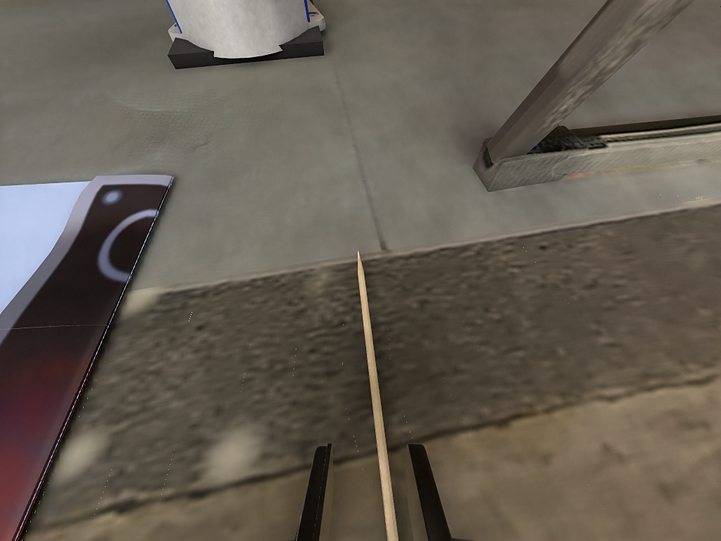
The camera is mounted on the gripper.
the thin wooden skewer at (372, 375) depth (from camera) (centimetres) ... 11.1
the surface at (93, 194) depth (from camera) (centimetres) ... 16.2
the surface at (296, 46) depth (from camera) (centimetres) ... 26.4
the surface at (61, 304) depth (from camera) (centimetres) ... 12.6
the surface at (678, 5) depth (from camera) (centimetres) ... 7.7
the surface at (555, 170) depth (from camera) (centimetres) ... 16.2
